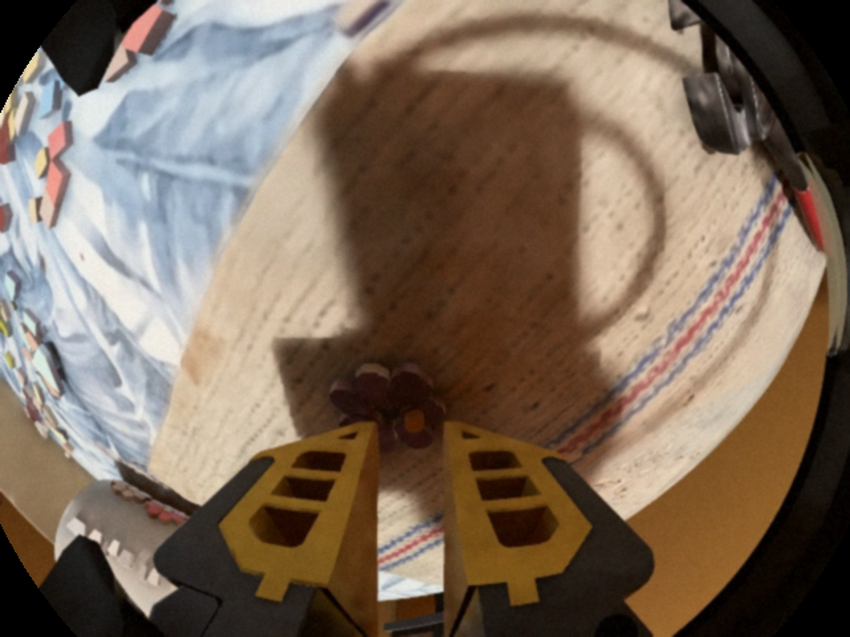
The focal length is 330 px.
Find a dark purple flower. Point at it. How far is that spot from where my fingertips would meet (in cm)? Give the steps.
Where the fingertips would meet: pixel (410, 431), depth ≈ 9.2 cm
Dark purple flower: pixel (416, 380), depth ≈ 9.3 cm
Ahead = object depth − fingertip depth = 9.3 − 9.2 = 0.1 cm
Right of the fingertips ≈ 0.2 cm
Down from the fingertips ≈ -1.6 cm
Total distance = √(ahead² + right² + down²) = √(0.1² + 0.2² + (-1.6)²) = 1.6 cm
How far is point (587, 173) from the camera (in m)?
0.07
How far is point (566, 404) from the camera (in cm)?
10.6
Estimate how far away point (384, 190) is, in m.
0.07
